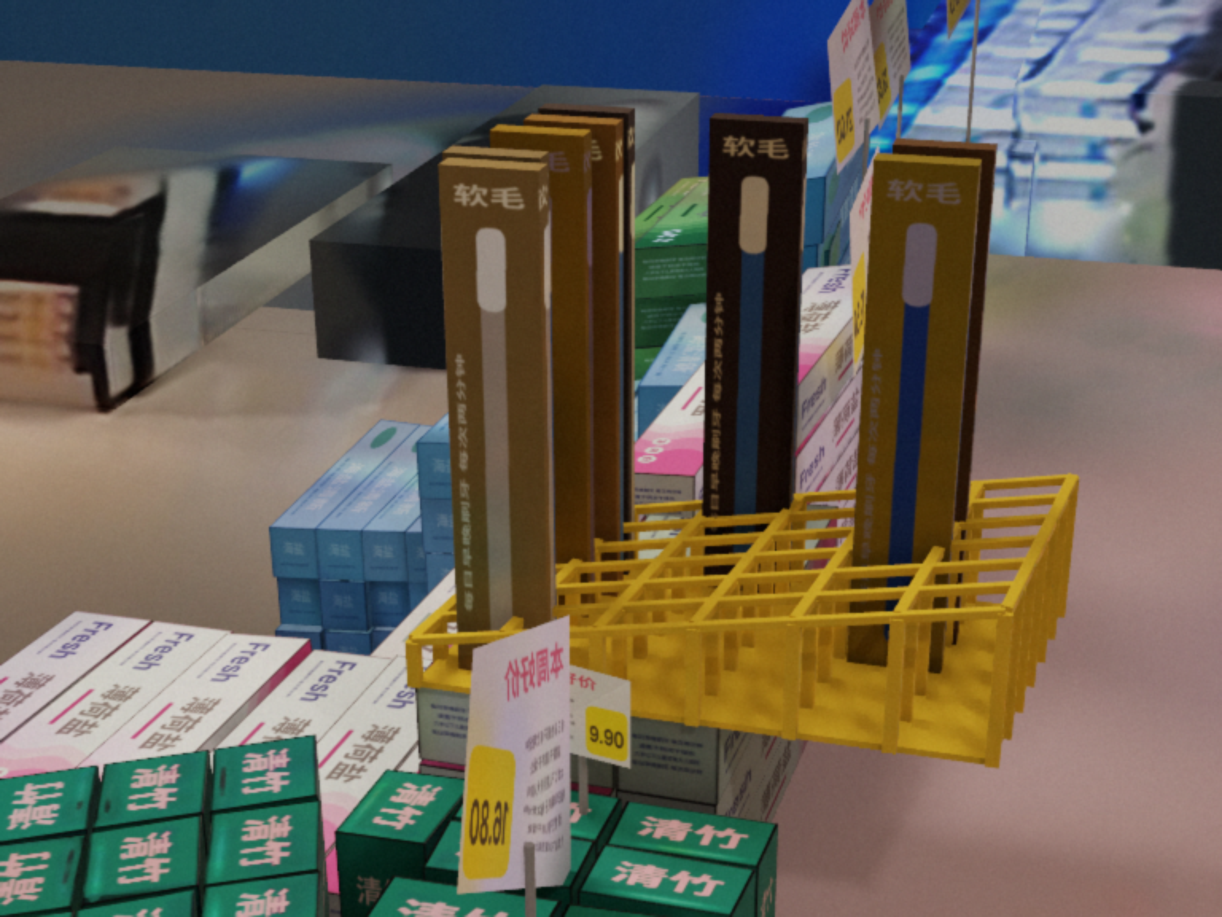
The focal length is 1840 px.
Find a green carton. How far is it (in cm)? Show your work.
Location: (268, 780)
Edge pixels: (211, 785), (317, 770)
Apparent size = sqrt((317 - 211)^2 + (785 - 770)^2) = 107 px
Physical size: about 4.6 cm
Depth = focal length * physical size / apparent size = 1840 * 4.6 / 107 = 79.1 cm
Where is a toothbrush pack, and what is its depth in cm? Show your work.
Location: (740, 148)
Edge pixels: (745, 514), (759, 114)
Apparent size = sqrt((759 - 745)^2 + (514 - 114)^2) = 400 px
Physical size: about 19.0 cm
Depth = focal length * physical size / apparent size = 1840 * 19.0 / 400 = 87.4 cm
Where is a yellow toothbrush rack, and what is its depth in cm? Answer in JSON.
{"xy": [667, 658], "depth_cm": 83.2}
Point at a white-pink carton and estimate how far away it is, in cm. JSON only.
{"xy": [81, 706], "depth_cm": 104.5}
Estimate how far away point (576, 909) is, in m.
0.722
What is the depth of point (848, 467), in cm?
109.5
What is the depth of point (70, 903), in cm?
72.7
